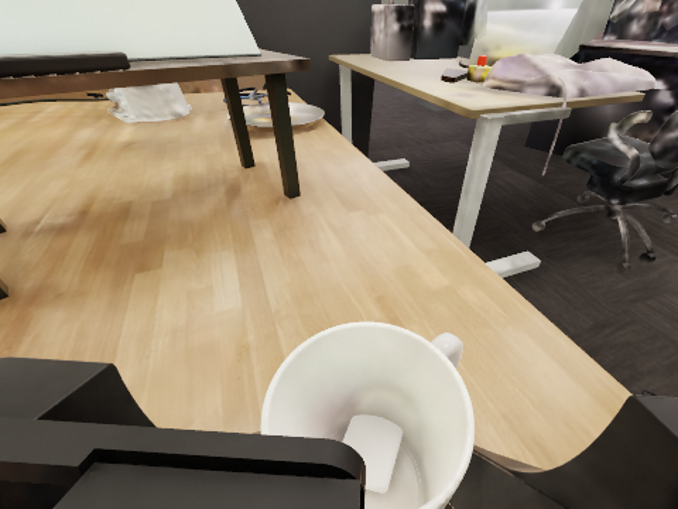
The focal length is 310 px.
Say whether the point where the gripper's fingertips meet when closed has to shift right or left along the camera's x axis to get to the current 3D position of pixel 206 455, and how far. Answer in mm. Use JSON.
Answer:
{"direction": "left", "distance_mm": 27}

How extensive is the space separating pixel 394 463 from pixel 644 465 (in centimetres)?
14.3

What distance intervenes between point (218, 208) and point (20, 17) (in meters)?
0.26

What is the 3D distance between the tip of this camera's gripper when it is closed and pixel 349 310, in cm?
18.6

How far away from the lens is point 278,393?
4.70 inches

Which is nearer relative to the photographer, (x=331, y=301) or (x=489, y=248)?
(x=331, y=301)

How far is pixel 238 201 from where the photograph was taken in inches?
20.67

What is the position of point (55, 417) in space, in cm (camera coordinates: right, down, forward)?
(-3.6, 2.1, 4.5)

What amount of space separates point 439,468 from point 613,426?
105 millimetres

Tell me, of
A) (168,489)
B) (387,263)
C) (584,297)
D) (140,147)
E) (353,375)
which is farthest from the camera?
(584,297)

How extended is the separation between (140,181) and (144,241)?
207 mm

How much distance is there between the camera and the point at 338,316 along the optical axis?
0.32 m

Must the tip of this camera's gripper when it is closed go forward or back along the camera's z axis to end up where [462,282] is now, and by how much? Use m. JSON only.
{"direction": "forward", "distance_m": 0.209}

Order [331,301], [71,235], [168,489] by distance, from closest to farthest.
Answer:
[168,489]
[331,301]
[71,235]

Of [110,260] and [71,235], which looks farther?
[71,235]

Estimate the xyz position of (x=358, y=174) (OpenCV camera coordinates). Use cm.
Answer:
(4.2, -15.3, 59.8)

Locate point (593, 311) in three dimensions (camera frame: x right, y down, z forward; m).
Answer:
(1.058, 0.236, 1.183)

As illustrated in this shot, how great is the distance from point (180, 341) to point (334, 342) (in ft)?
0.74

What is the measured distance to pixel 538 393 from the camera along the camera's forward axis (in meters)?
0.24

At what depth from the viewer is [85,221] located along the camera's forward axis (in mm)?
491

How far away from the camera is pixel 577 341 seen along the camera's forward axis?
1079 millimetres

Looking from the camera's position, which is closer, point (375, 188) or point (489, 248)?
point (375, 188)

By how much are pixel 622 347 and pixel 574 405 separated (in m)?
1.21

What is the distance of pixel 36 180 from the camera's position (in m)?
0.61

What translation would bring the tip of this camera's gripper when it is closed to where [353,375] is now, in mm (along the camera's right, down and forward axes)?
(-4, -24, 13)

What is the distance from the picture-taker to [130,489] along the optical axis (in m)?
0.03

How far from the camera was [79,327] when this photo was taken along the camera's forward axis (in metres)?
0.33
